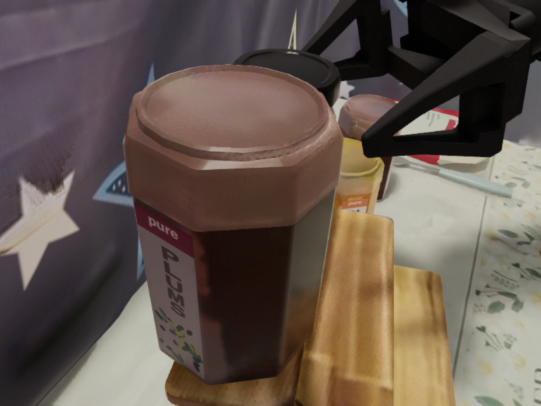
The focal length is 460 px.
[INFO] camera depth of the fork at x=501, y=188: 22.2 inches
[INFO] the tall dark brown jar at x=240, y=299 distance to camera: 6.2 inches
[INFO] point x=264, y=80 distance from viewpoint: 6.5 inches
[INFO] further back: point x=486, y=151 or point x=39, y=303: Point x=39, y=303
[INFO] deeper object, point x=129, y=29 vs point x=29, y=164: Point x=129, y=29
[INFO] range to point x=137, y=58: 13.6 inches
